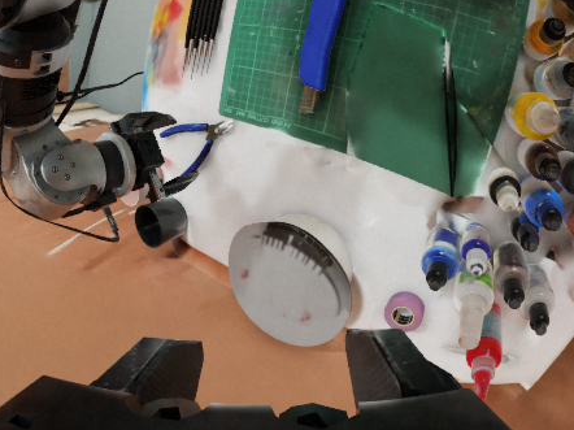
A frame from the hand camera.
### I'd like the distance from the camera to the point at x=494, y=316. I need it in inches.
About 10.7in

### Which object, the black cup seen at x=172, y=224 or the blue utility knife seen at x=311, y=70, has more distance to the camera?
The black cup

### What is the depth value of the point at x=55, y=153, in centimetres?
About 21.2cm

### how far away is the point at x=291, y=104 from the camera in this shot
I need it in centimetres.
About 34.3cm

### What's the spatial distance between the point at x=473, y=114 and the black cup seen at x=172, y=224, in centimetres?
About 40.1cm

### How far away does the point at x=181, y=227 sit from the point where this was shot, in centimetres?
About 47.7cm

